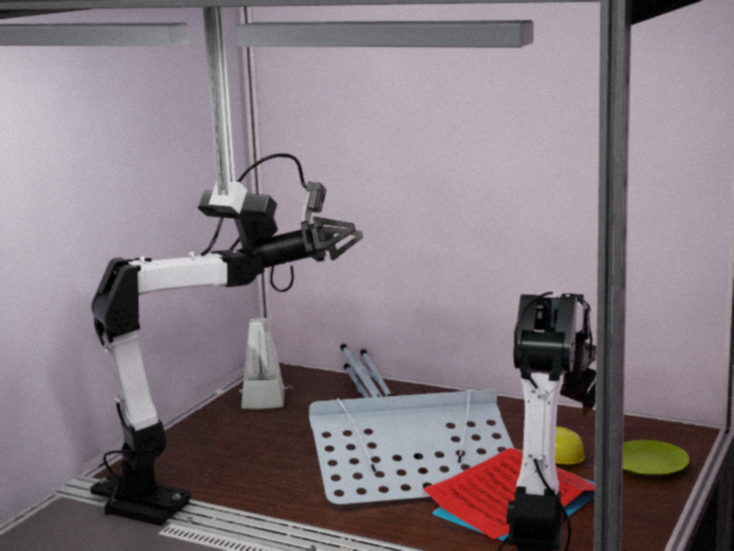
Camera distance of the music stand seen at <401, 430>? Use centimetres.
Answer:
235 cm.
Work out whether the white metronome seen at <256, 392> or the green plate seen at <677, 459> is the more distant one.
Answer:
The white metronome.
What is the true 3D distance from the spot at <116, 429> to the green plate seen at <677, 459>? Use centimetres.
Answer:
117 cm.
If you stretched a string from the music stand seen at <401, 430> straight to the white metronome seen at <256, 392>, how long would it be? Use centimetres.
Answer:
45 cm.
Compute the depth of the spot at <266, 254> in camera coordinates. Use centimetres.
Answer:
223 cm.
Depth reading at the spot at <50, 310>? Use centimetres.
Answer:
224 cm.
What is the depth value of the spot at <116, 429>? Use centimetres.
Answer:
246 cm.
